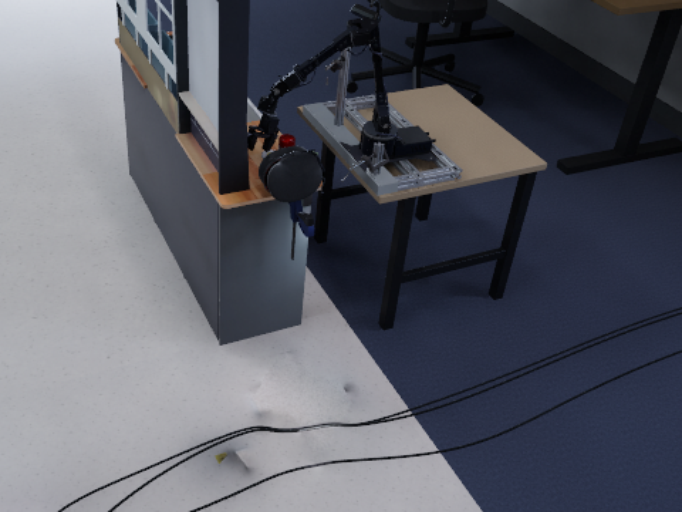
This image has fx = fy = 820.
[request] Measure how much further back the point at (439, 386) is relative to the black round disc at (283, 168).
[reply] 0.32 m
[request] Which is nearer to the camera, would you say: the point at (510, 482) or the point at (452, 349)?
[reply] the point at (510, 482)
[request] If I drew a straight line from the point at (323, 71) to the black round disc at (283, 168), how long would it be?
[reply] 2.05 m
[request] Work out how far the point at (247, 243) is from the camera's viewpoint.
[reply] 2.23 m
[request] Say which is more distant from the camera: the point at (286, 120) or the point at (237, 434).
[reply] the point at (286, 120)
